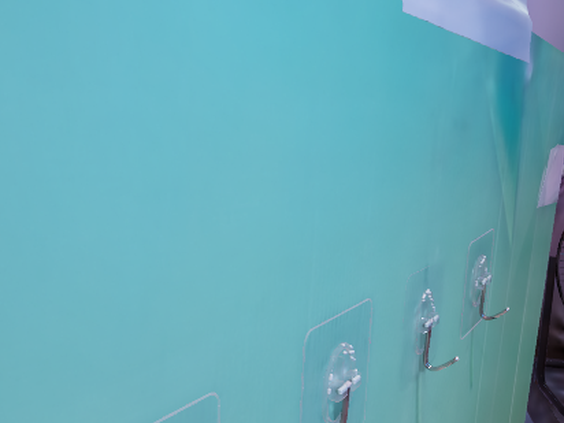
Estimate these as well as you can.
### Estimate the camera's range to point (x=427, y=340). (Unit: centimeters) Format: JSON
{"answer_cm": 32.3}

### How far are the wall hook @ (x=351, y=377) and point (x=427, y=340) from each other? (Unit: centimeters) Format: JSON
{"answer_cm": 9.2}

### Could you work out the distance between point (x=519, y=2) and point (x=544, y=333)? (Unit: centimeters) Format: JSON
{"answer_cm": 138.8}

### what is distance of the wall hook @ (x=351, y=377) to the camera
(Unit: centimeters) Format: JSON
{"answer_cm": 24.3}

